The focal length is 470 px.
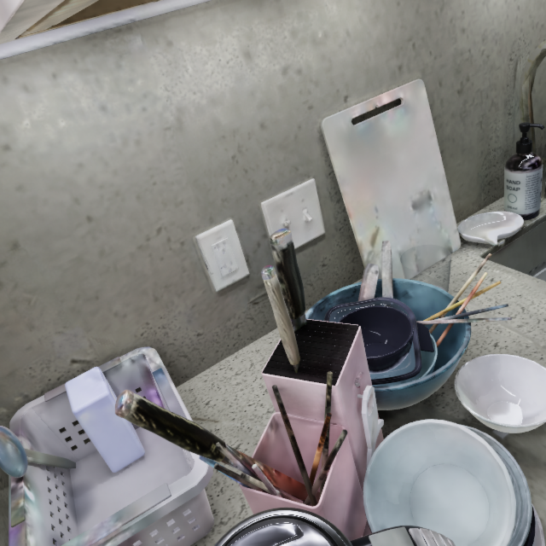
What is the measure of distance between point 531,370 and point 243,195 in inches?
20.27

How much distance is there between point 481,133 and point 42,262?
3.117ft

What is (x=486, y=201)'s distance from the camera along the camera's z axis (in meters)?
1.162

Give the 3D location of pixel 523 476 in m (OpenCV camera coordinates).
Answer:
(0.256, 0.208, 0.476)

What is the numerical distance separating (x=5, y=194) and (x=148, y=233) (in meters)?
0.202

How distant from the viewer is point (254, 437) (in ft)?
2.390

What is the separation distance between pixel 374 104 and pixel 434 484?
65.2 centimetres

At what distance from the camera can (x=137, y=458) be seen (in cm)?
73.8

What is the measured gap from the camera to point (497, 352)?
29.67 inches

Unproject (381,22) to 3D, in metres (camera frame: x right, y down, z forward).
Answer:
(0.193, -0.445, 0.828)

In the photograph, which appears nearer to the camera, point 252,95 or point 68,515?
point 68,515

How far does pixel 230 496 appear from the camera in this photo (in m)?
0.651

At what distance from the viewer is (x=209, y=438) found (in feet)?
1.459

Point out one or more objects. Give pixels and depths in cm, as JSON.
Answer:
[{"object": "black handled utensil", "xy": [160, 419], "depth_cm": 41.5}, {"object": "white bowl", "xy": [504, 409], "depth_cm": 65.6}]

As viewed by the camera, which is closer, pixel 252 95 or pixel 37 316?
pixel 37 316

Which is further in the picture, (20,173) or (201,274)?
(201,274)

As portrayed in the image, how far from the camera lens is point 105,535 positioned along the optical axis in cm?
49.8

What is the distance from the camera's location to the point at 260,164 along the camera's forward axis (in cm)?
80.1
